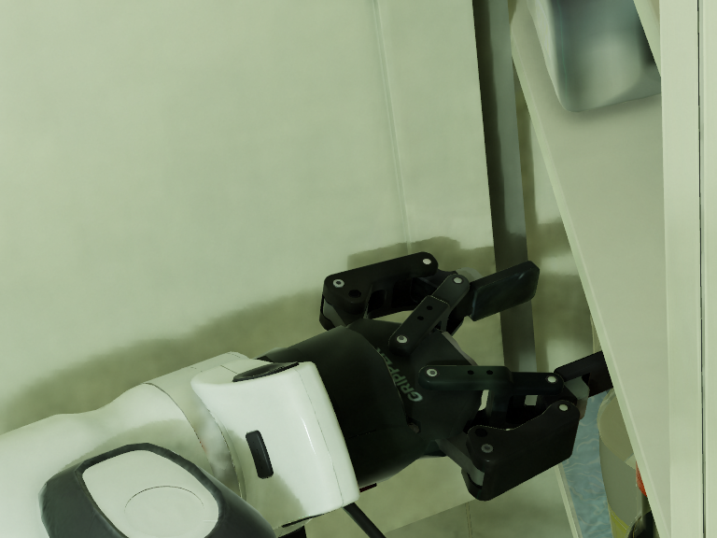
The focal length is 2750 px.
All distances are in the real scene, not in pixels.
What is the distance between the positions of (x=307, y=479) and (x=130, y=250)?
0.19 m

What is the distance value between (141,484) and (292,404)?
78mm

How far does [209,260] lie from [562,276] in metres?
0.25

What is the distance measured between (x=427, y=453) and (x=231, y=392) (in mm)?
117

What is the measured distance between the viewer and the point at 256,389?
117.8cm

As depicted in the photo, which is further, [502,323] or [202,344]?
[502,323]

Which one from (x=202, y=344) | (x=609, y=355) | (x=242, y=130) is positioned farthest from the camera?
(x=202, y=344)

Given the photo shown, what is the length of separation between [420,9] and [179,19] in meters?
0.12

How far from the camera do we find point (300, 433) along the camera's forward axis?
1167 mm

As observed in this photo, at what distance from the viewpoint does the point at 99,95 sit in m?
1.23

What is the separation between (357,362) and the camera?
1242mm

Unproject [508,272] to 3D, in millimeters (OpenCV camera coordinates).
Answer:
(73, 2, 1340)

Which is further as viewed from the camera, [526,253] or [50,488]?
[526,253]

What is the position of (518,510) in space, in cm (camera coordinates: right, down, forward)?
(9.6, 14.5, 165.5)

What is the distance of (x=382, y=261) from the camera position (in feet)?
4.37

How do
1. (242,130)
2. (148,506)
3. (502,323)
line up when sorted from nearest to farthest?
(148,506)
(242,130)
(502,323)

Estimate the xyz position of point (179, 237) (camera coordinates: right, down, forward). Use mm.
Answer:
(-85, -15, 1316)

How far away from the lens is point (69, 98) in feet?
4.03

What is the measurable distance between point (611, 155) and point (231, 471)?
0.23 meters

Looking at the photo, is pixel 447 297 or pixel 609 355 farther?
pixel 447 297

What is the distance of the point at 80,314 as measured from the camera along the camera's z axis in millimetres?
1327

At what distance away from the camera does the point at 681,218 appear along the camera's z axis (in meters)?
0.80

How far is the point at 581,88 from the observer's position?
1268 millimetres
